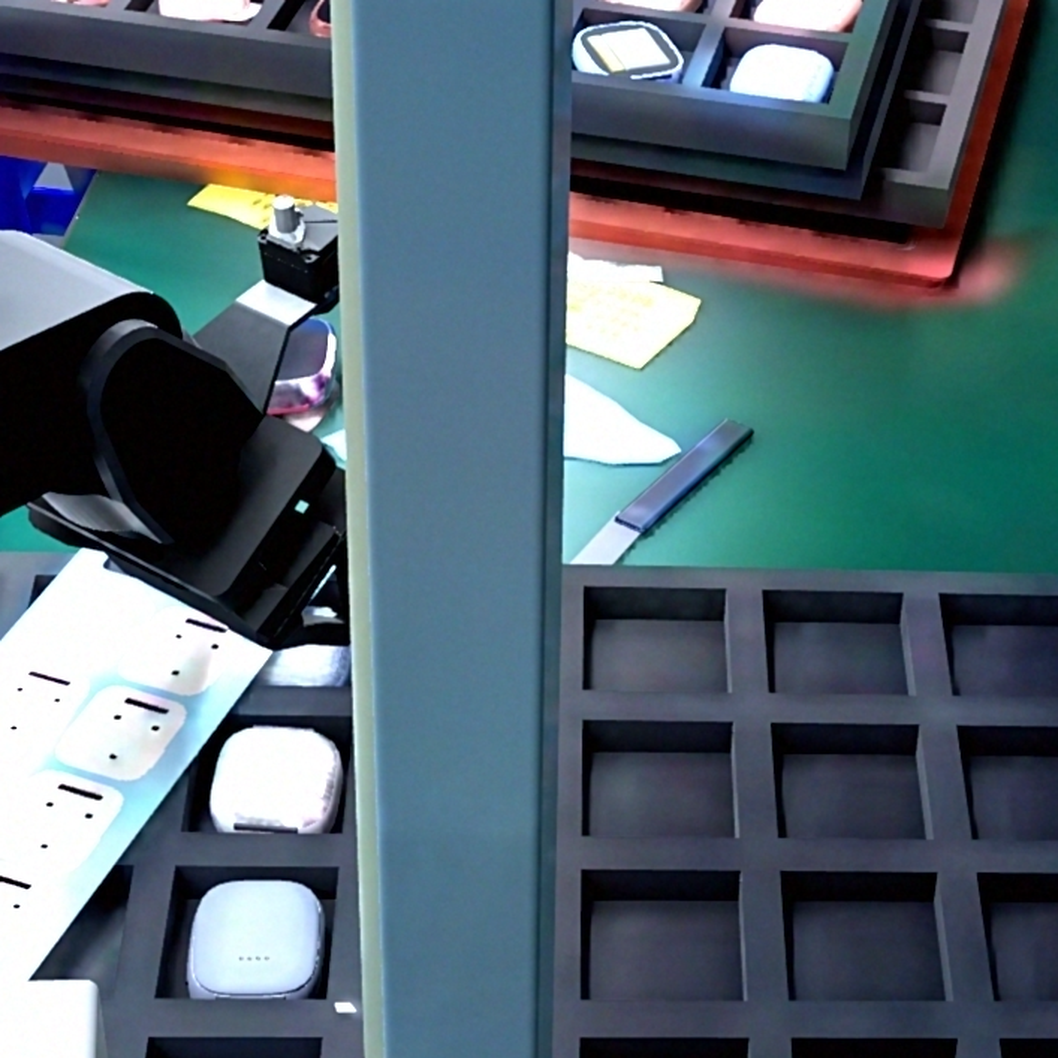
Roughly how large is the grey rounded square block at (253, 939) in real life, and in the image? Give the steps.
True size: about 4.1 cm
Edge pixels: (194, 939), (318, 939)
Size in the image = 318 - 194 = 124 px
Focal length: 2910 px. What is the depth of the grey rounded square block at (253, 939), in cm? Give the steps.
Distance from the camera = focal length * true size / size in the image = 2910 * 4.1 / 124 = 96.2 cm
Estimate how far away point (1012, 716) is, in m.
1.098
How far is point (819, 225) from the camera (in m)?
1.417
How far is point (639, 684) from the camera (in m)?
1.121
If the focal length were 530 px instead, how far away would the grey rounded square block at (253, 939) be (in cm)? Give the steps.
Distance from the camera = focal length * true size / size in the image = 530 * 4.1 / 124 = 17.5 cm
